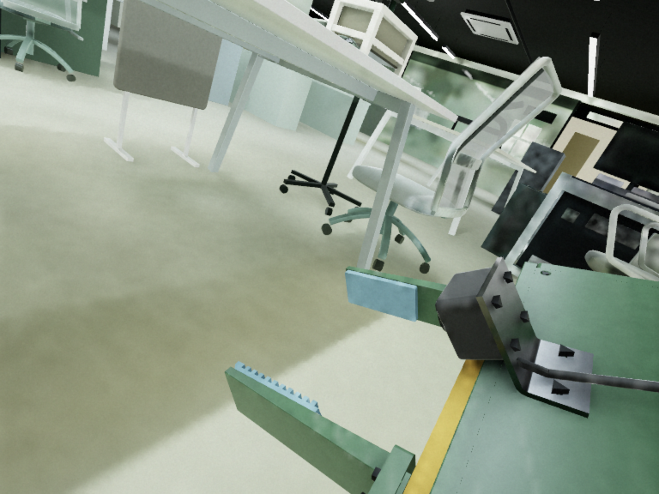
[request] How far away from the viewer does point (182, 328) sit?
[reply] About 89.4 centimeters.
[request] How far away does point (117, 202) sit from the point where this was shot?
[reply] About 133.1 centimeters.
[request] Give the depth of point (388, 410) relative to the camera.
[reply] About 90.9 centimeters.
